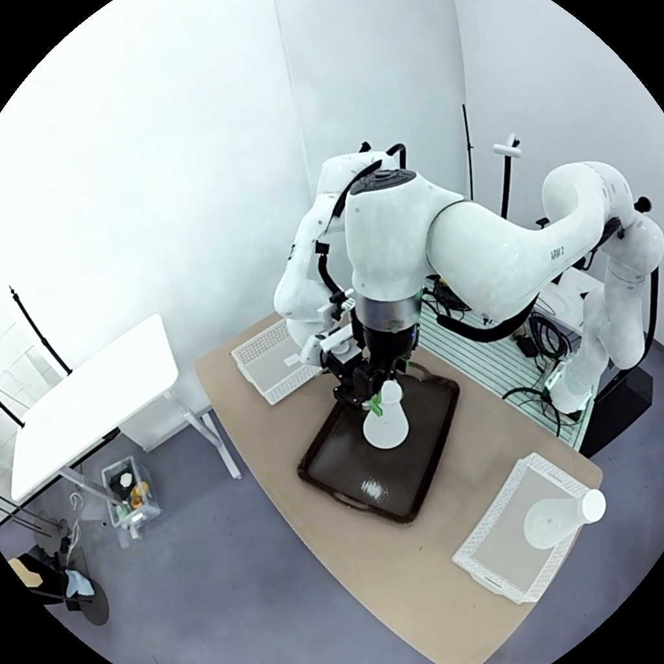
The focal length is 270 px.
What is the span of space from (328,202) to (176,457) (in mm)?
1846

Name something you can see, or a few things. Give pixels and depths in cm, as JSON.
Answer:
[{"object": "translucent conical flask", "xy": [561, 519], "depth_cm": 25.2}, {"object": "white plastic basket", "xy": [278, 375], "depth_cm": 80.4}]

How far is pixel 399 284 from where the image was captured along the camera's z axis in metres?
0.284

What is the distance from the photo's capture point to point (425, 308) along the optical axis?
1141 millimetres

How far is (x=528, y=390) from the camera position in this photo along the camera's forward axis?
2.477ft

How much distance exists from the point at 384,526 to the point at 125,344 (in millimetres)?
1279

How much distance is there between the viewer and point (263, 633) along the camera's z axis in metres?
0.728

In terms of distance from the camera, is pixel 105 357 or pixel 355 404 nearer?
pixel 355 404

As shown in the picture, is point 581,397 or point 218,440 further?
point 218,440

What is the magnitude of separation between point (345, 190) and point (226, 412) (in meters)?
0.666

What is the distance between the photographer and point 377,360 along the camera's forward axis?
1.255 ft

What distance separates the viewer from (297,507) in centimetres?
51.9

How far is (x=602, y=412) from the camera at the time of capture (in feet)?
2.832

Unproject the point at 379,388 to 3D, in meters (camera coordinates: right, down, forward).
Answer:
(0.074, 0.087, 0.414)

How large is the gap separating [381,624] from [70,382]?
1915 mm

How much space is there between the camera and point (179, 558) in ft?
3.374

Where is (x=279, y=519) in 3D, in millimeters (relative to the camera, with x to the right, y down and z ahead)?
(-286, 1014, 1223)

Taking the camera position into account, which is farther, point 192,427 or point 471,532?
point 192,427
